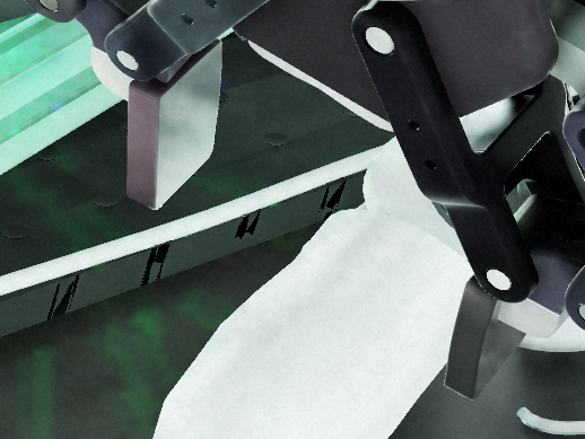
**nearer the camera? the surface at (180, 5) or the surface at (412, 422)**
Going with the surface at (180, 5).

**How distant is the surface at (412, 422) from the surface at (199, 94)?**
~95 millimetres

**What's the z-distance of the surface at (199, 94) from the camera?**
529 millimetres from the camera.

